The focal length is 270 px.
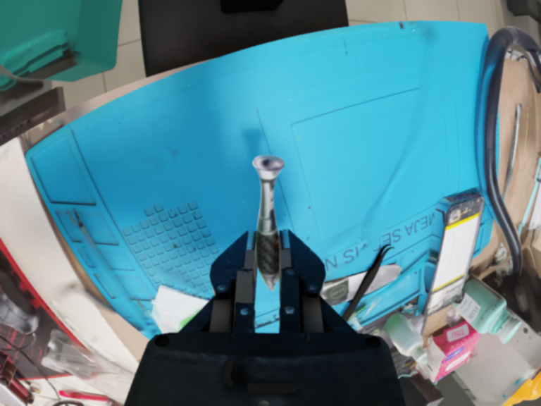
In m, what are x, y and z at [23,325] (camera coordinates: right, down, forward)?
(-0.238, 0.118, 0.160)

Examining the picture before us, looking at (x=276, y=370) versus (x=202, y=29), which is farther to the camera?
(x=202, y=29)

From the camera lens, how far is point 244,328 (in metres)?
0.097

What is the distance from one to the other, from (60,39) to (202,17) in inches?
14.15

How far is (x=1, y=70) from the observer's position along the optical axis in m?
0.379

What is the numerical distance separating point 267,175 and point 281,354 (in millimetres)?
85

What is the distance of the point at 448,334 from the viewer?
1.036 ft

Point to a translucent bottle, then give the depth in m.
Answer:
[411, 341], 0.251 m

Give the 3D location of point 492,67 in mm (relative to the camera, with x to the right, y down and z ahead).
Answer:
(225, -138, 181)

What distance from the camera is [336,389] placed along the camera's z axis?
6.1 cm

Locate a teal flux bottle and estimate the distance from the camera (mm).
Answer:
(489, 311), 246 mm

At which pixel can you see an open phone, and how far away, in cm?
(439, 291), 28.0 cm

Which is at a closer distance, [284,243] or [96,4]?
[284,243]

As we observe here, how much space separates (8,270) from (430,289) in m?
0.454

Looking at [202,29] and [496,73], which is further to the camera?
[202,29]

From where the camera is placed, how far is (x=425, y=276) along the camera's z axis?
0.279m

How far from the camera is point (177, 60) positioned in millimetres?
576

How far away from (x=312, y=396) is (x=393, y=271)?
230 millimetres

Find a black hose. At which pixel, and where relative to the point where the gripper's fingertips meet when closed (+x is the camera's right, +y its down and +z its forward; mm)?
(500, 38), offset (245, -204, -1)

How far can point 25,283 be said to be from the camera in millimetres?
167

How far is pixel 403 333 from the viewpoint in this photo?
0.864ft
